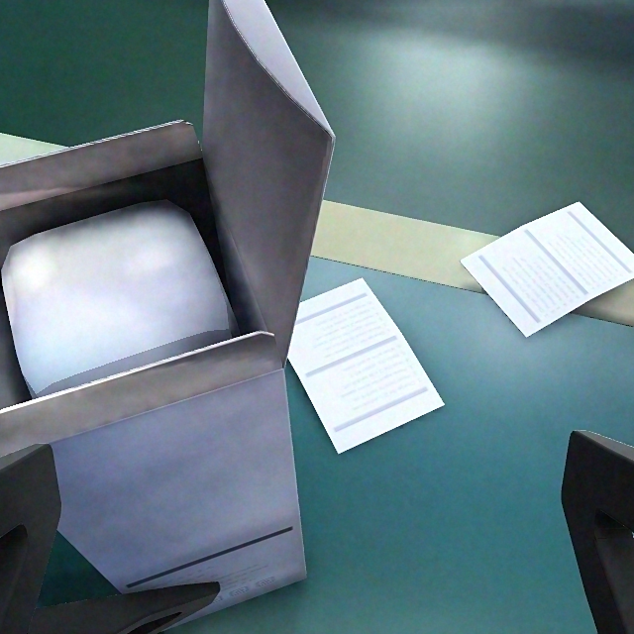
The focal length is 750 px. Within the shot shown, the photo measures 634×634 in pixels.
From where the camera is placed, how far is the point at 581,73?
0.498m

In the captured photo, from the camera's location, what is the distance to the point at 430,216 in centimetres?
43.0

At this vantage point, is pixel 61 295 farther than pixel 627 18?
No

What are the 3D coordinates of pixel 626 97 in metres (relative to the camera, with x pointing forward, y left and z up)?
(0.485, -0.200, 0.142)

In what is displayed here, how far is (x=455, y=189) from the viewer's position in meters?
0.442

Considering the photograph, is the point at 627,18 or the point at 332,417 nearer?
the point at 332,417

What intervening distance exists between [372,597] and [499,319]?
0.156m

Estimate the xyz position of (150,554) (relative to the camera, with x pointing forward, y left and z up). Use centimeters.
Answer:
(22.6, 5.0, -7.1)

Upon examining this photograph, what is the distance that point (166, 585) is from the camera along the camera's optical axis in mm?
257

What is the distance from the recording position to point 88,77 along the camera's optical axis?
0.500m

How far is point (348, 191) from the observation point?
442 mm

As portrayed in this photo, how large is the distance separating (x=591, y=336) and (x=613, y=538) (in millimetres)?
286

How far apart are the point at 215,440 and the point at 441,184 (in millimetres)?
303

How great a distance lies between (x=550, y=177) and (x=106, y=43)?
0.313 m

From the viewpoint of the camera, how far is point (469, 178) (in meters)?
0.447

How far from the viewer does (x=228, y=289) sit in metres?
0.246

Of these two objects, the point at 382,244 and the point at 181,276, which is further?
the point at 382,244
